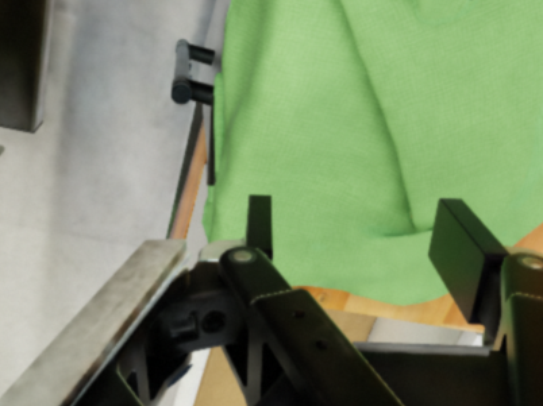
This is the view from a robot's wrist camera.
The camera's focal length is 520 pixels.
left or right of the gripper, the spot at pixel 503,119?
Answer:
right
Is the fingertip distance to the spot at pixel 319,239 shorter than 10 cm?
Answer:
yes
Along the gripper's pointing direction, how far is the fingertip plane from the spot at pixel 503,119?
Answer:
7.3 cm
Which direction, up or down in its own view, must the hand go to point right at the spot at pixel 503,119?
Answer:
up
